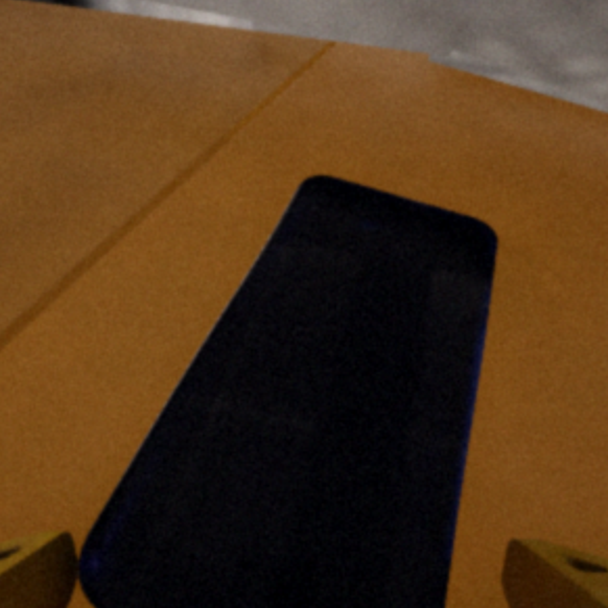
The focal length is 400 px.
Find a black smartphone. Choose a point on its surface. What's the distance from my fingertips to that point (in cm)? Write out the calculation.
Where the fingertips would meet: pixel (281, 553), depth ≈ 8.8 cm
Black smartphone: pixel (324, 452), depth ≈ 10.4 cm
Forward = object depth − fingertip depth = 10.4 − 8.8 = 1.6 cm
Right of the fingertips ≈ 1.2 cm
Down from the fingertips ≈ -1.8 cm
Straight-line distance = √(forward² + right² + down²) = √(1.6² + 1.2² + (-1.8)²) = 2.7 cm
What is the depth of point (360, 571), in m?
0.09
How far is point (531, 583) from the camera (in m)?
0.08
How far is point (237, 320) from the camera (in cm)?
12.7
